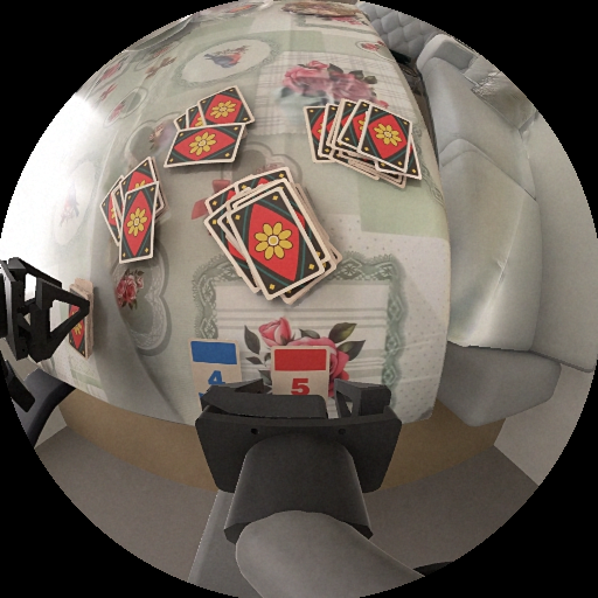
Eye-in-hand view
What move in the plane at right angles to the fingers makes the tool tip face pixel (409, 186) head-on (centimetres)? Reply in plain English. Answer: Move 11.4 cm to the right and 19.8 cm up.
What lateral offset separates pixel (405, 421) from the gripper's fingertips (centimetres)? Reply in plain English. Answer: I'd say 12.6 cm to the right.
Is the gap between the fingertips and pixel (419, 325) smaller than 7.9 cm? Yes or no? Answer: No.
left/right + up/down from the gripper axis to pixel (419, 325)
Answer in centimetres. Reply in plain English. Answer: The alignment correction needed for pixel (419, 325) in the gripper's frame is 12.2 cm to the right and 5.4 cm up.
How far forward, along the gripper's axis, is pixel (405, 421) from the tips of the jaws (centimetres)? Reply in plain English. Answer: 0.6 cm more.
